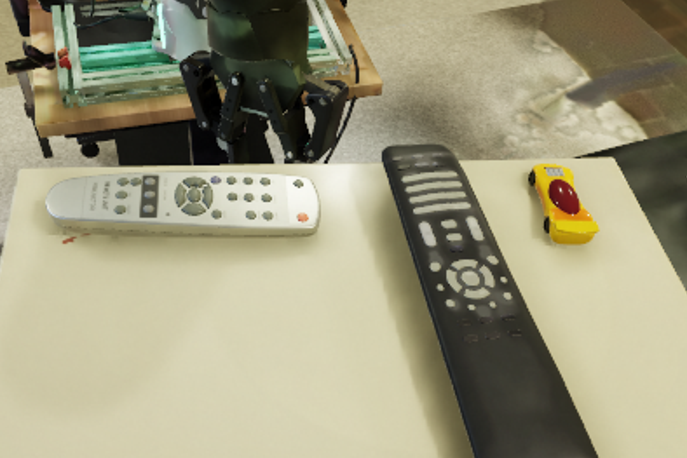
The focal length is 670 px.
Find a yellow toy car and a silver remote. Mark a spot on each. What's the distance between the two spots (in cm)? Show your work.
Yellow toy car: at (576, 222), depth ≈ 42.3 cm
Silver remote: at (150, 208), depth ≈ 39.9 cm
Difference in the image plane ≈ 26.5 cm
Depth difference = 42.3 - 39.9 = 2.4 cm
Total distance = sqrt(difference in the image plane^2 + depth difference^2) = sqrt(26.5^2 + 2.4^2) = 26.6 cm
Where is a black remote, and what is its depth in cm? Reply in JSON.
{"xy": [448, 222], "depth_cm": 39.7}
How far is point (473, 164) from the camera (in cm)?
47.2
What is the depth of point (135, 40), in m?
1.19
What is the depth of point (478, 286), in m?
0.37
